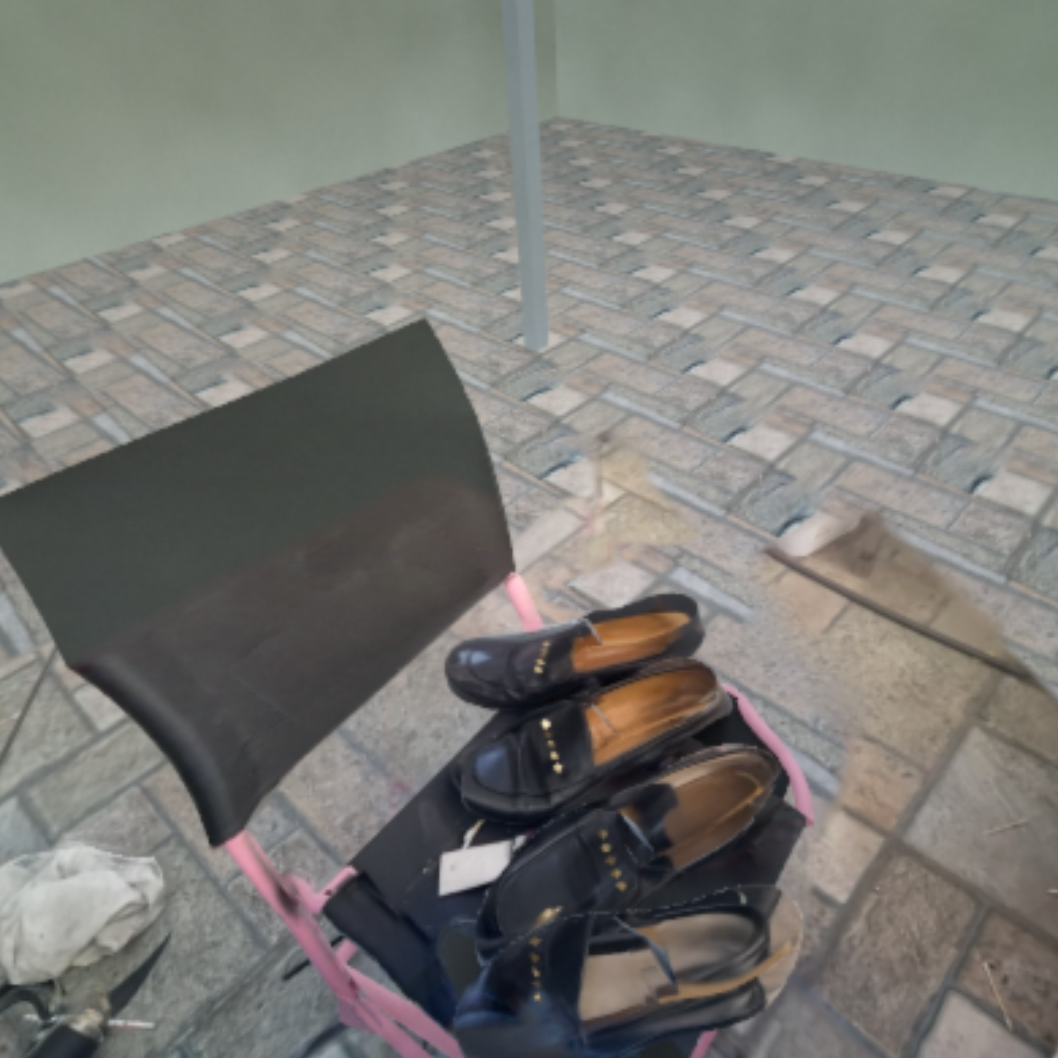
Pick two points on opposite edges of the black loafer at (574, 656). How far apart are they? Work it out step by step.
Real size ≈ 28.9 cm
Edges: (450, 686), (702, 626)
Apparent size = √((702 − 450)² + (686 − 626)²) = 259 px
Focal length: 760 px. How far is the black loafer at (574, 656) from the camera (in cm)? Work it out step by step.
Depth = focal length × real size ÷ apparent size = 760 × 28.9 ÷ 259 = 84.8 cm
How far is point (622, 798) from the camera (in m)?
0.692
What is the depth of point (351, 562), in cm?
70.6
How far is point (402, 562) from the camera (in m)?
0.750
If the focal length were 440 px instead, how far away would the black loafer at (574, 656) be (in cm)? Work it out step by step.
Depth = focal length × real size ÷ apparent size = 440 × 28.9 ÷ 259 = 49.1 cm
